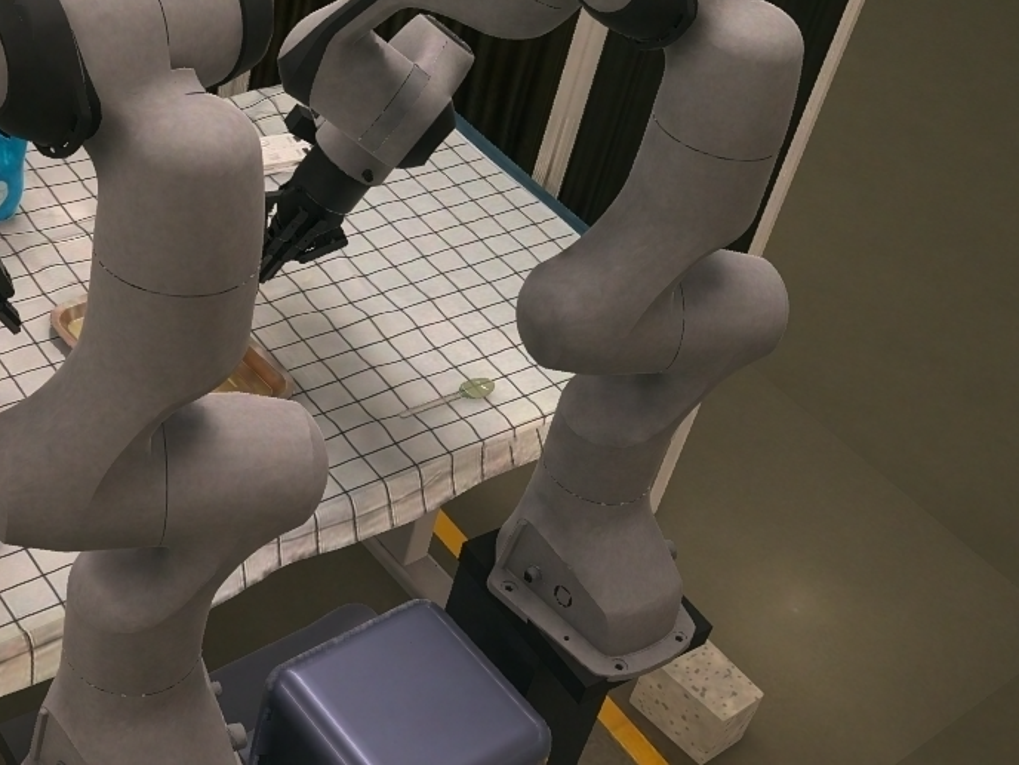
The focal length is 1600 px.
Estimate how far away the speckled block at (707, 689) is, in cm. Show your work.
True size ≈ 15.0 cm
Endpoints: (664, 733), (733, 664)
Size in the image = √((733 − 664)² + (733 − 664)²) = 98 px
Distance = focal length × true size / size in the image = 1600 × 15.0 / 98 = 244.9 cm
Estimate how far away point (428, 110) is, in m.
1.551
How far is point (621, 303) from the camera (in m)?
1.354
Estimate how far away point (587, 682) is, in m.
1.521
